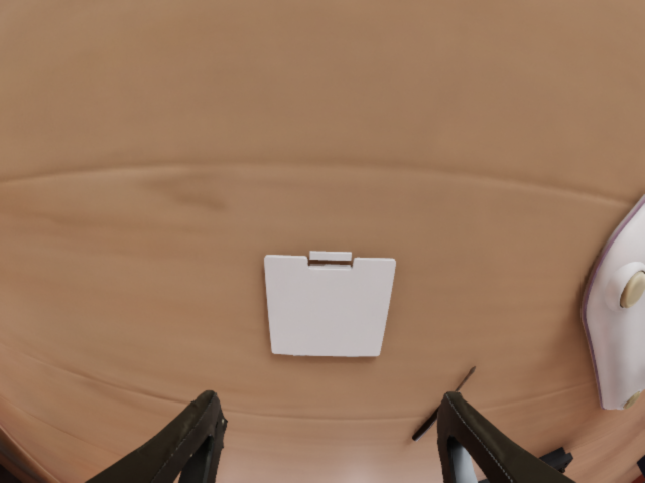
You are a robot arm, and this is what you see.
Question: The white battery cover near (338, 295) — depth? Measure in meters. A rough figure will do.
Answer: Approx. 0.14 m.

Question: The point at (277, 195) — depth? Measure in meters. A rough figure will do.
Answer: Approx. 0.13 m.

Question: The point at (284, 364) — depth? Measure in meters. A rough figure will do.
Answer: Approx. 0.17 m.

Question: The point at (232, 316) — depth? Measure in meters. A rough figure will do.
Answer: Approx. 0.15 m.

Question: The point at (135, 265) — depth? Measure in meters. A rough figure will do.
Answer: Approx. 0.14 m.

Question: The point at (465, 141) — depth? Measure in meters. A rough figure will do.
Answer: Approx. 0.11 m.

